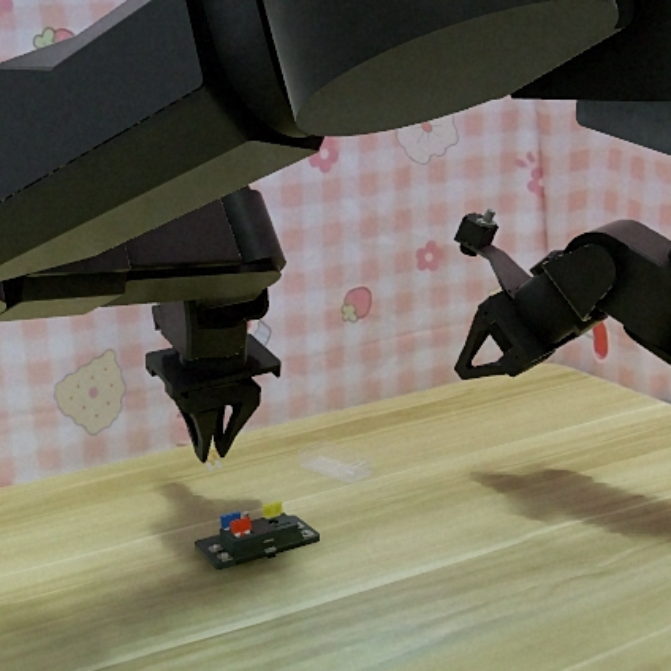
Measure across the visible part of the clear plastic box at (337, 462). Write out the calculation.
True span ≈ 7.8 cm
Edge pixels: (299, 450), (371, 473)
Apparent span = √((371 - 299)² + (473 - 450)²) = 76 px
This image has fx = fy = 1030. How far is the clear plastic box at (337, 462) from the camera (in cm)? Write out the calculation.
Depth = focal length × true span / apparent span = 1030 × 7.8 / 76 = 105.7 cm
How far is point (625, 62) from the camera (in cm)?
39.8
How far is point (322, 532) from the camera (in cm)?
88.9
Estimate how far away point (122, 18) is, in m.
0.434
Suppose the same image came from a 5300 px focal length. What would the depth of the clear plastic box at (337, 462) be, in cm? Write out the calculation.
Depth = focal length × true span / apparent span = 5300 × 7.8 / 76 = 543.9 cm
